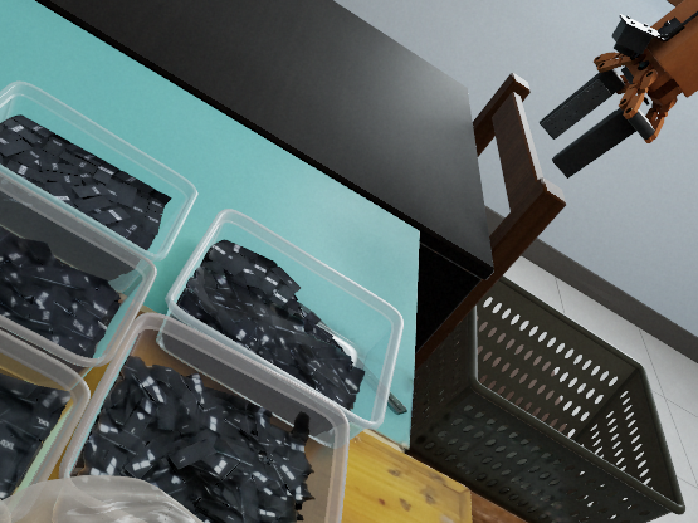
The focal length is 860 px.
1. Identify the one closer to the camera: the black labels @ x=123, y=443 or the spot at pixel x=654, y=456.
black labels @ x=123, y=443
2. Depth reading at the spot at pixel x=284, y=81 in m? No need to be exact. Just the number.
1.07
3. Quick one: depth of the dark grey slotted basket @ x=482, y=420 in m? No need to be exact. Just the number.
1.05
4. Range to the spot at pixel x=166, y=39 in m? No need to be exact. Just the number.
0.96
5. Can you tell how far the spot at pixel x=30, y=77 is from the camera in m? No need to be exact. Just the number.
0.76
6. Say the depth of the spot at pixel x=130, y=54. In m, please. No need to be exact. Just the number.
0.90
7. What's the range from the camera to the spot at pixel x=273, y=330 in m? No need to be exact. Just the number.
0.64
